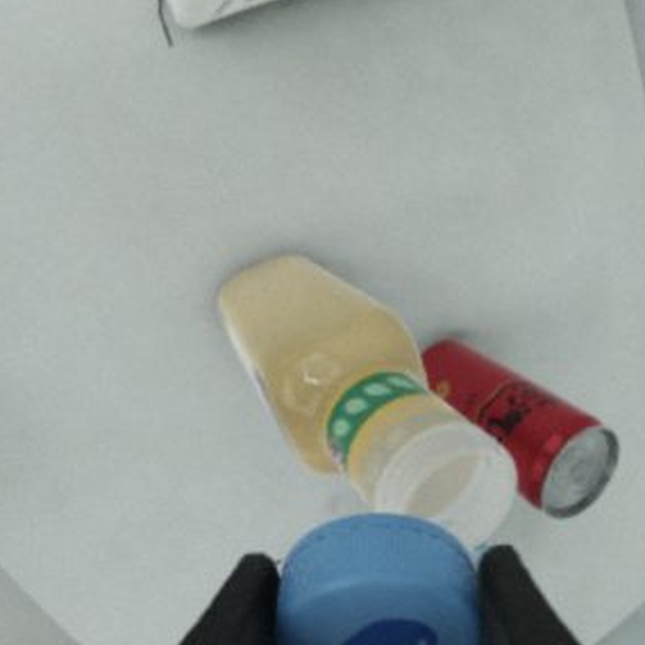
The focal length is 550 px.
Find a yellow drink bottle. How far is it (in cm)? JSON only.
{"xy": [346, 378], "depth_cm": 18.4}
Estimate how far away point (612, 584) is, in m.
0.614
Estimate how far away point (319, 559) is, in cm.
7.0
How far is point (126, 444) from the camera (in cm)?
29.9
